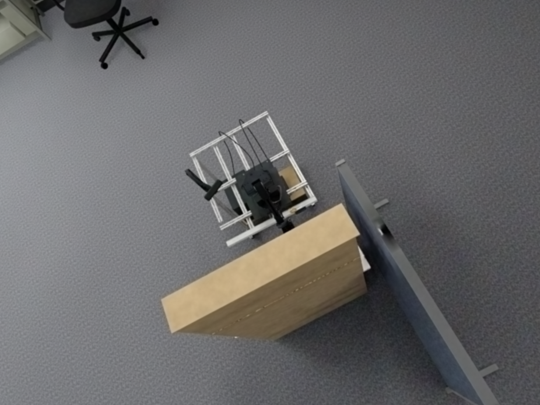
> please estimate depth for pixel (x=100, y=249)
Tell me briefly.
Roughly 2.82 m.
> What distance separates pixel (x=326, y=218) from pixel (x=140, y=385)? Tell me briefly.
Around 1.87 m.
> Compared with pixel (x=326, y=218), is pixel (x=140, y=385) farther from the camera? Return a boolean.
True
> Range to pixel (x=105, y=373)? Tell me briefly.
Roughly 2.49 m.
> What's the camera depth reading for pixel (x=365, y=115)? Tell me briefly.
I'd say 2.63 m.
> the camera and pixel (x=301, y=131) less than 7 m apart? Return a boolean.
True
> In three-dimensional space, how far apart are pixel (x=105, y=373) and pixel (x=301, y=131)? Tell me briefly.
~2.02 m
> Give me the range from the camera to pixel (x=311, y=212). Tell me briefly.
Somewhere near 2.50 m.
